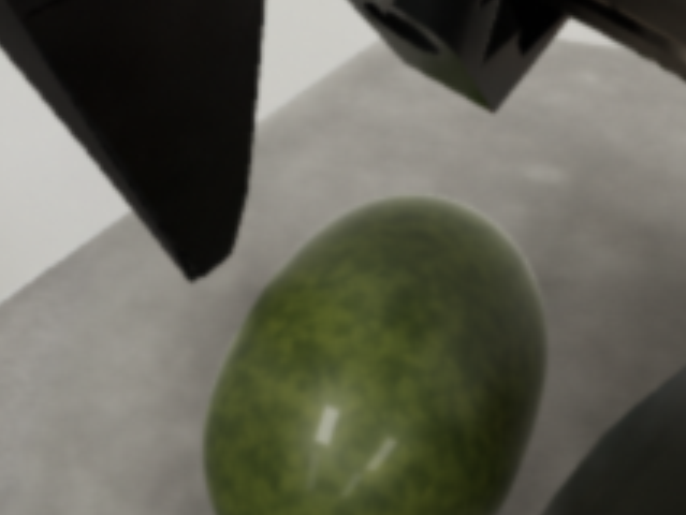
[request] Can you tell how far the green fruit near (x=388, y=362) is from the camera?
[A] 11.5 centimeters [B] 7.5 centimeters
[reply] A
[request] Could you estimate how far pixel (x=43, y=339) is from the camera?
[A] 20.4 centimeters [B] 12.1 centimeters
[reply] A
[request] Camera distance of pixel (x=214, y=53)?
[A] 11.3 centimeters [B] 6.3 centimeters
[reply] A
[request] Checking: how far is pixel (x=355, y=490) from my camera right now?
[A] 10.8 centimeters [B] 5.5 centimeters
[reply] A
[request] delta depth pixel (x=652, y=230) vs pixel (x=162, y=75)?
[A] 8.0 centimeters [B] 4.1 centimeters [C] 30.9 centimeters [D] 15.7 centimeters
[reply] D
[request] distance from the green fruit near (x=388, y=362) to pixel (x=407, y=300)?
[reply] 1.2 centimeters.
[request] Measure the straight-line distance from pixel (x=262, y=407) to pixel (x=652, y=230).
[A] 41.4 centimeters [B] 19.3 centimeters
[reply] B
